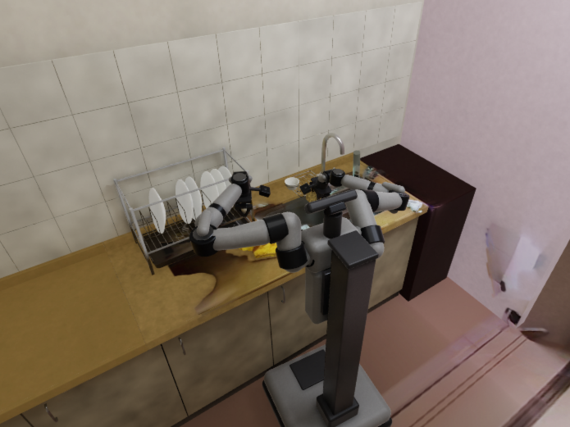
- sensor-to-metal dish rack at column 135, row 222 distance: 1.60 m
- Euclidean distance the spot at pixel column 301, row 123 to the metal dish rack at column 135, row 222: 0.99 m
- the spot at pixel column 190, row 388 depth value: 1.87 m
